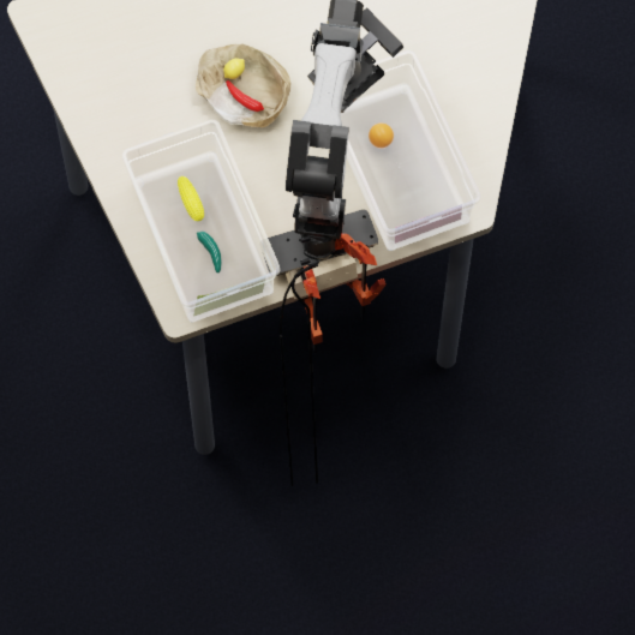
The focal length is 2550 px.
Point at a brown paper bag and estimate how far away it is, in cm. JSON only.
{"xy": [262, 83], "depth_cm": 460.6}
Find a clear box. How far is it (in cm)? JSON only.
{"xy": [185, 268], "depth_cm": 446.8}
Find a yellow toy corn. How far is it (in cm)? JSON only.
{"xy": [197, 208], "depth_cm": 448.0}
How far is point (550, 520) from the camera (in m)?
5.04
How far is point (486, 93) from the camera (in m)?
4.59
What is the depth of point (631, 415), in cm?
512.2
